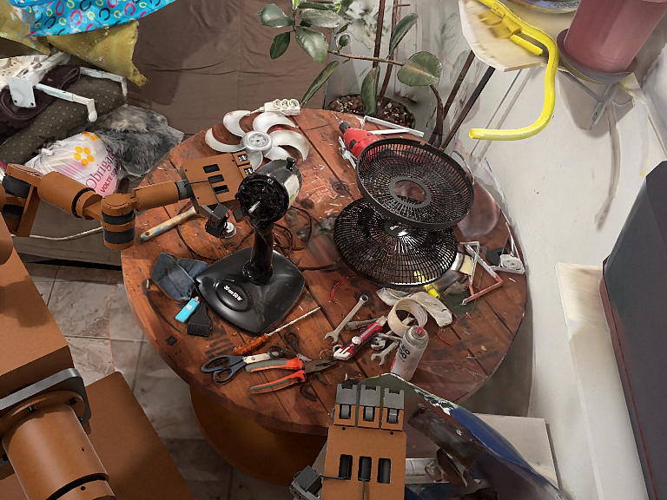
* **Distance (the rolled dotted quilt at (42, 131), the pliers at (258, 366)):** 1.2m.
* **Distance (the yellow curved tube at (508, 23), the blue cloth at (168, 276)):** 0.9m.
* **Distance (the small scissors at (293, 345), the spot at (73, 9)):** 1.3m.
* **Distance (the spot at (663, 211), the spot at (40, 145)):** 1.9m.
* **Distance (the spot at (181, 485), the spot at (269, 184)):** 0.9m.
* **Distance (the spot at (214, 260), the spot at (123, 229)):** 0.3m.
